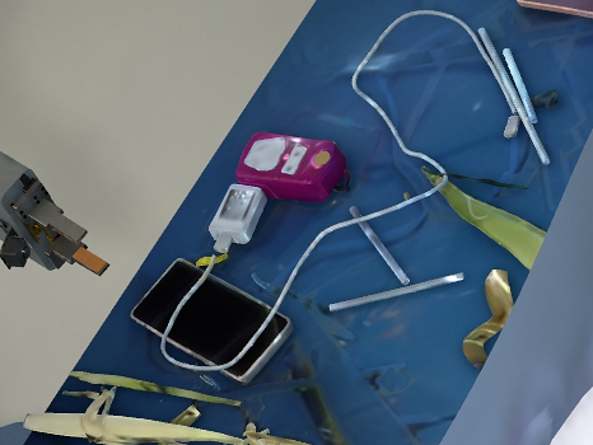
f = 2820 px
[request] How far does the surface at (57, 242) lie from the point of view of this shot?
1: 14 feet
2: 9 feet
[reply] 2
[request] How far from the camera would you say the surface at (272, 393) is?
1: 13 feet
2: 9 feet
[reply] 2
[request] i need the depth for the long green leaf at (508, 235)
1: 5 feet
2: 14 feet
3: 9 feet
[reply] 3
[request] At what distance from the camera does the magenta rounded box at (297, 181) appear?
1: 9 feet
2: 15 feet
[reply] 1
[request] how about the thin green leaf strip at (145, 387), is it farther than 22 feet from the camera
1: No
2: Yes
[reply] 1
